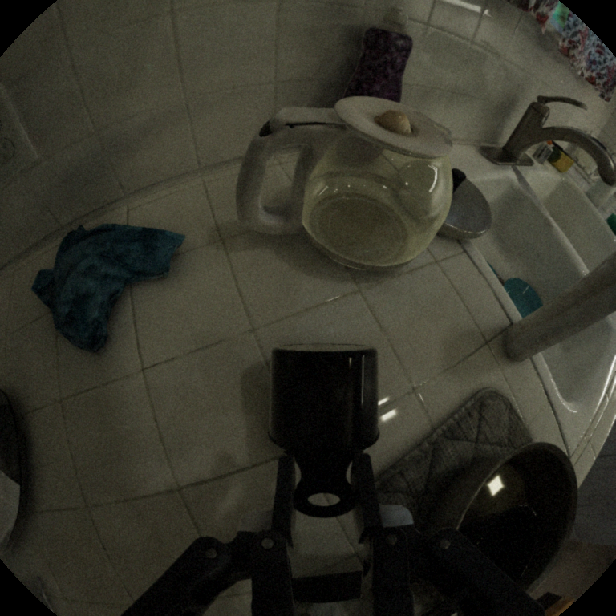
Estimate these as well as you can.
Operator: Which of the tube at x=597, y=284 and the blue cloth at x=77, y=272 is at the front, depth-wise?
Robot: The tube
Operator: Now determine: the black scoop at x=301, y=401 or the glass coffee carafe at x=359, y=192, which is farther from the camera?
Robot: The glass coffee carafe
Operator: The purple soap bottle at x=387, y=70 is further than the surface at x=301, y=403 by how much? Measure in centimeters.
Robot: About 8.1 cm
Operator: quick q: the surface at x=46, y=281 under 10 cm from the cam? Yes or no?
Robot: No
Operator: Is the surface at x=578, y=377 more distant from the camera than 60 cm? Yes or no?
Robot: No
Operator: Length of the straight line joining the purple soap bottle at x=387, y=70 and the tube at x=597, y=284? Measure in centimeters.
Robot: About 31.0 cm
